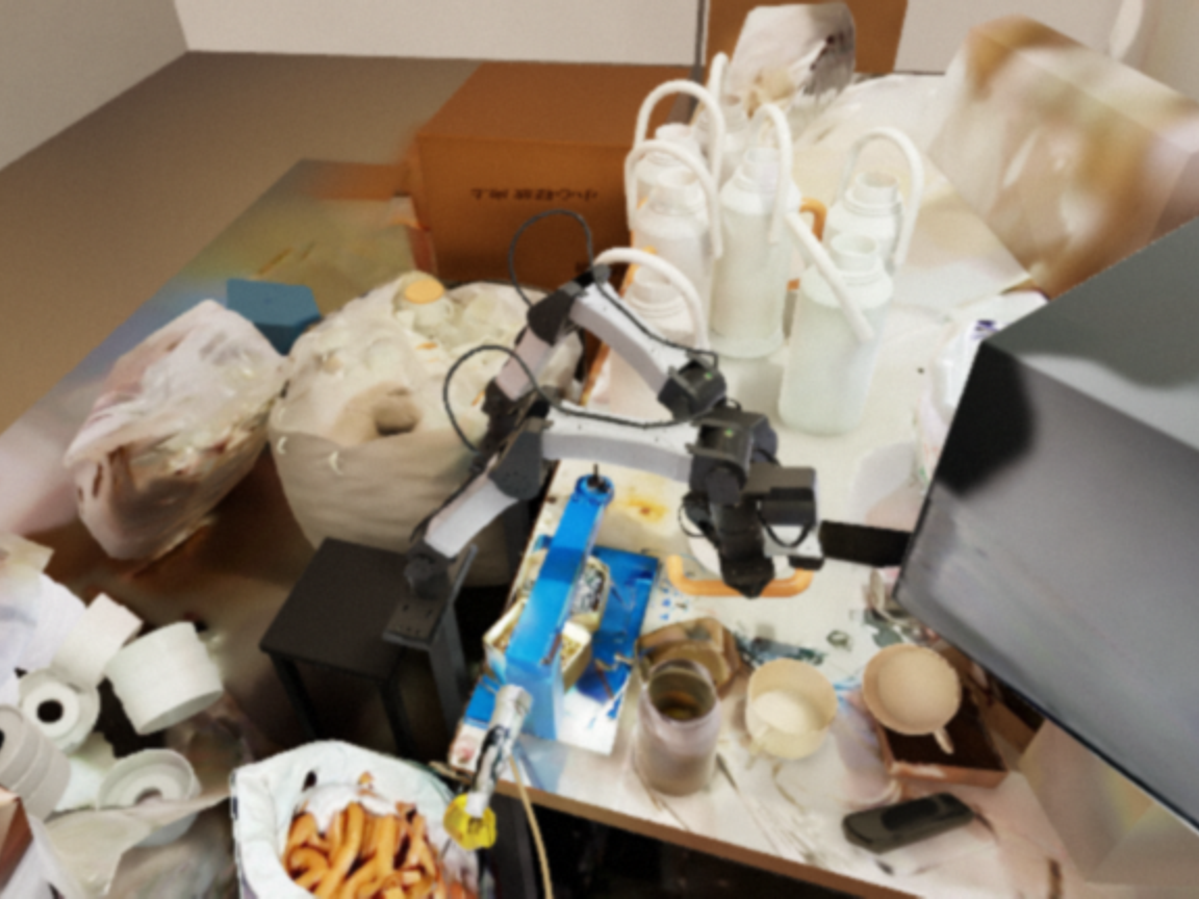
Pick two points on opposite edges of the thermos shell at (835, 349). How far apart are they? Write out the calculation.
True size ~ 36.1 cm
Edges: (833, 436), (838, 235)
Size in pixels = sqrt((838 - 833)**2 + (436 - 235)**2) = 201 px
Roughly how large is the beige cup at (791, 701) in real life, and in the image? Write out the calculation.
True size ~ 12.7 cm
Edges: (786, 758), (796, 660)
Size in pixels = sqrt((796 - 786)**2 + (758 - 660)**2) = 99 px
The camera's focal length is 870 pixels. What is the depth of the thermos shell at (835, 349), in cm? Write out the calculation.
Distance from the camera = focal length * true size / size in pixels = 870 * 36.1 / 201 = 156.3 cm
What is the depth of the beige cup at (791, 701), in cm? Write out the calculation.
Distance from the camera = focal length * true size / size in pixels = 870 * 12.7 / 99 = 111.6 cm
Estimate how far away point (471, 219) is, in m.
2.596
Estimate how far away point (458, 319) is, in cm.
224.3
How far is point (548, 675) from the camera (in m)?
1.086
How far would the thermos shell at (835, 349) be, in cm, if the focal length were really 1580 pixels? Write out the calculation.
Distance from the camera = focal length * true size / size in pixels = 1580 * 36.1 / 201 = 283.8 cm
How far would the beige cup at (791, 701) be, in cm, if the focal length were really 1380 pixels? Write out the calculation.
Distance from the camera = focal length * true size / size in pixels = 1380 * 12.7 / 99 = 177.0 cm
